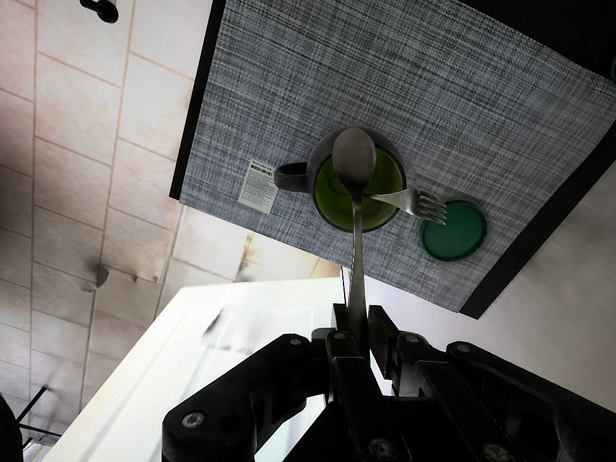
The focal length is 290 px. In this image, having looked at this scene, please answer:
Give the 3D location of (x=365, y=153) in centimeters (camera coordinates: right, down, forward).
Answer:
(4.4, -5.9, 22.2)

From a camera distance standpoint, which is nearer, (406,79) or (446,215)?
(406,79)

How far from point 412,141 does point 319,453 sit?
34.9 centimetres

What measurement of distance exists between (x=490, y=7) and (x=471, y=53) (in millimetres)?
42

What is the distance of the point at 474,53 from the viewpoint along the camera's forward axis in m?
0.312

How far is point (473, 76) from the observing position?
1.050ft

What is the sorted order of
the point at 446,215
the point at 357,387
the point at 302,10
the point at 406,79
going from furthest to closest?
1. the point at 446,215
2. the point at 406,79
3. the point at 302,10
4. the point at 357,387

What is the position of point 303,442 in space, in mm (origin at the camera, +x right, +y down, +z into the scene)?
(-1, 53, 72)

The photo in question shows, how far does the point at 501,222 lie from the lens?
0.386 metres

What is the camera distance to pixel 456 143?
34.9cm

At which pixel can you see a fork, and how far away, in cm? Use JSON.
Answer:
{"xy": [412, 198], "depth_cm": 25.7}

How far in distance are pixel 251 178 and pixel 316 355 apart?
0.302 m

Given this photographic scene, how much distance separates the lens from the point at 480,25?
0.302 metres

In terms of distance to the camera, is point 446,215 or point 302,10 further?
point 446,215

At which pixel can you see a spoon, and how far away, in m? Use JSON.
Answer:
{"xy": [351, 172], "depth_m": 0.218}

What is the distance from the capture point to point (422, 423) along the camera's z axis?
3.10 inches

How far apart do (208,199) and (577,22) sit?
18.13 inches

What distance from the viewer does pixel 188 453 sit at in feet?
0.221

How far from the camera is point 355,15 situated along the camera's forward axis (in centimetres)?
30.4
